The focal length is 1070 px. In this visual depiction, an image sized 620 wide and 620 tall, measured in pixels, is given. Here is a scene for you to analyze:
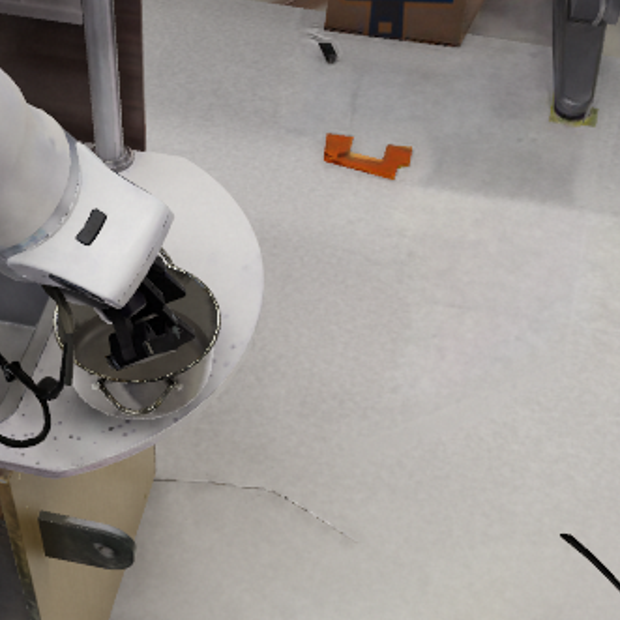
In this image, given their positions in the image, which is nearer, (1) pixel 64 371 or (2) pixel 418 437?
(1) pixel 64 371

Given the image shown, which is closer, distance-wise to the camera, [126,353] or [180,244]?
[126,353]

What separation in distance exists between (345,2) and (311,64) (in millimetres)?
144

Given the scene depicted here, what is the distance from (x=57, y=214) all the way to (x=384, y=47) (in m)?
1.742

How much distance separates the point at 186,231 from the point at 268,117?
1.095m

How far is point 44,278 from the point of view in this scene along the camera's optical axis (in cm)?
59.4

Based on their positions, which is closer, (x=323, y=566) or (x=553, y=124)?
(x=323, y=566)

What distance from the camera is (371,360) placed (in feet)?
5.421

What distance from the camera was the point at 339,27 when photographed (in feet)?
7.345

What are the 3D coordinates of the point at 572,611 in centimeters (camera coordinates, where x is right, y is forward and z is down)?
(33.7, 139.0, 39.0)

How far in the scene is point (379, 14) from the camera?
7.240ft

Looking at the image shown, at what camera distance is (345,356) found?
5.423ft

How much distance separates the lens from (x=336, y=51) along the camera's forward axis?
220.3 centimetres

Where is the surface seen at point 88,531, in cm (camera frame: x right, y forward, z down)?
(-19.0, 89.6, 19.0)

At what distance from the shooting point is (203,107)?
2047 millimetres

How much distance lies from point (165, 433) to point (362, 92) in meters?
1.396

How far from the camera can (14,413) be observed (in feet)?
2.716
